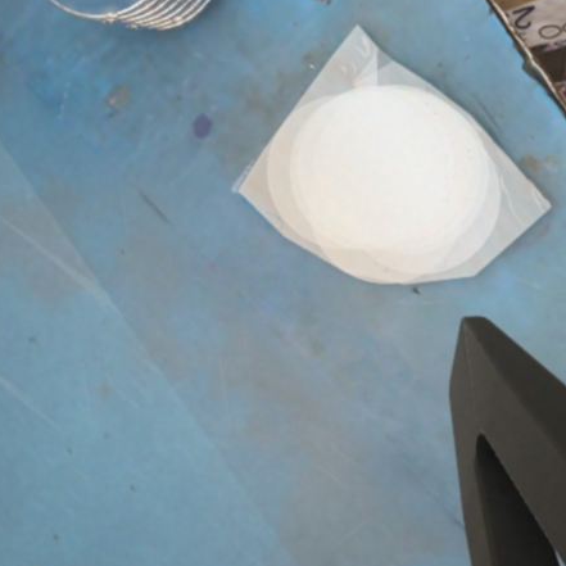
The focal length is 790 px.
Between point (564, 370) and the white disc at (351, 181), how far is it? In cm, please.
~12.2 cm
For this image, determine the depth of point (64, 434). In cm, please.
~42.3 cm
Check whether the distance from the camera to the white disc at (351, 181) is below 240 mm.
no
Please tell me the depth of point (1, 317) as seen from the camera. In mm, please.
~420 mm
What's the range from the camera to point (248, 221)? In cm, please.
~36.9 cm
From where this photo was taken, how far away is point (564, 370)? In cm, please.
~34.3 cm
